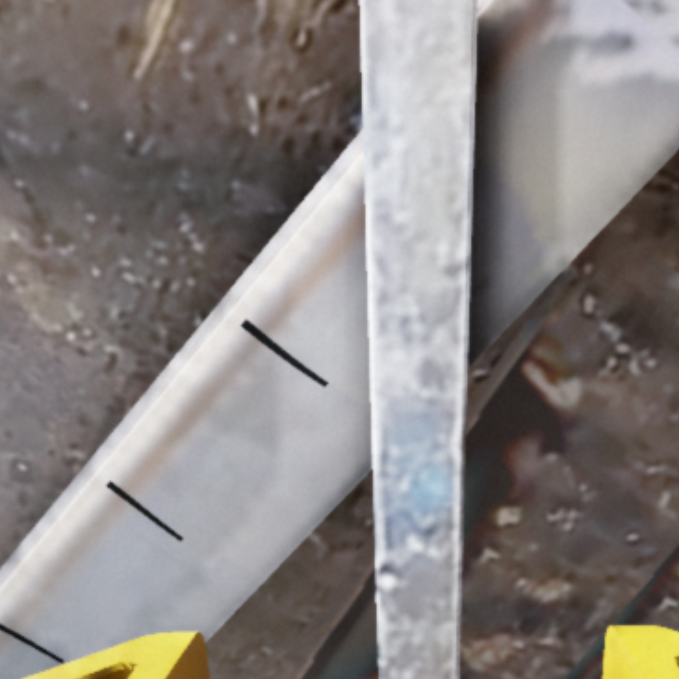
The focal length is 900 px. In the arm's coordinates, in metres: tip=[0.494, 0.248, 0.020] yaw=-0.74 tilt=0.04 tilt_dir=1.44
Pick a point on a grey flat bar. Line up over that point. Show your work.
Grey flat bar: at (422, 420)
Going straight down, the gripper lands at: (411, 314)
Offset right in the image ≈ 0.002 m
Offset up in the image ≈ -0.024 m
Image right, in the arm's axes = (cos(yaw), sin(yaw)) = (cos(-0.74), sin(-0.74)) = (0.738, -0.674)
Image up, in the arm's axes = (-sin(yaw), cos(yaw)) = (0.674, 0.738)
Move = offset right × image right + offset up × image up = 0.002 × (0.738, -0.674) + (-0.024) × (0.674, 0.738) = (-0.015, -0.019) m
Target = tip + move = (0.494, 0.248) + (-0.015, -0.019) = (0.479, 0.229) m
Length of the move = √((-0.015)² + (-0.019)²) = 0.024 m
Lined up already (within 0.02 m)? 0.024 ≥ 0.02, so no
